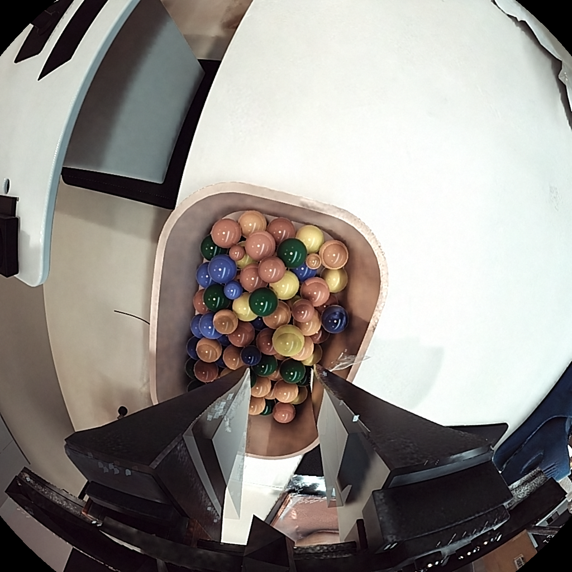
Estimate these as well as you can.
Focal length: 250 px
Operator: I need the actual distance from the orange bead at column 222, row 325 to pixel column 117, row 236, not the on-screen one.
Robot: Approx. 42.0 inches.
Operator: Can you measure the yellow ball at column 285, row 339 to the green ball at column 290, row 366?
Robot: Approx. 1.2 inches.
Operator: Please tell me the depth of the yellow ball at column 285, row 339 as seen from the camera.
Robot: Approx. 5.3 inches.
Operator: Pixel column 223, row 532 further away than pixel column 494, row 125?
Robot: Yes.
Operator: So which is further, pixel column 404, row 296 or pixel column 117, row 236?
Robot: Pixel column 117, row 236.
